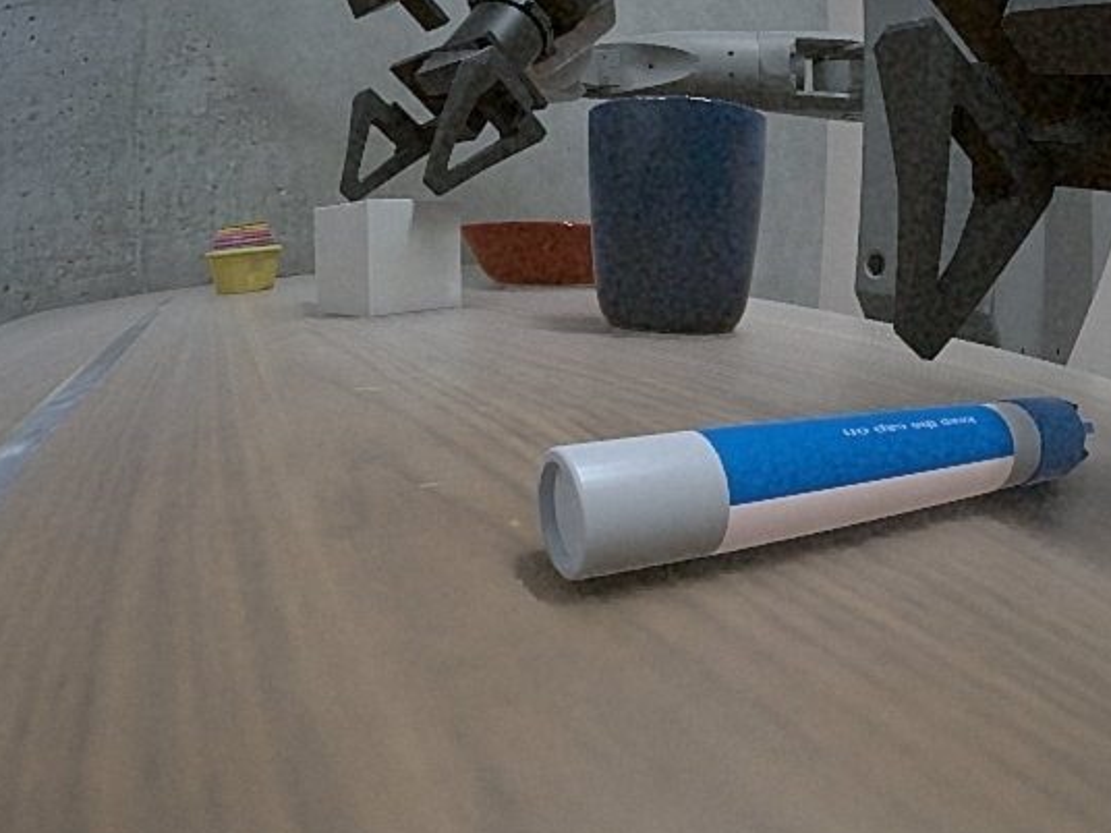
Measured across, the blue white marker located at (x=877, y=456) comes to 16 mm.
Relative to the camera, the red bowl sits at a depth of 529 mm.
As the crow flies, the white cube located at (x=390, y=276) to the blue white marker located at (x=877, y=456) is 323 mm.
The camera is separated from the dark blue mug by 268 mm.
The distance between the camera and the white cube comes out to 352 mm.
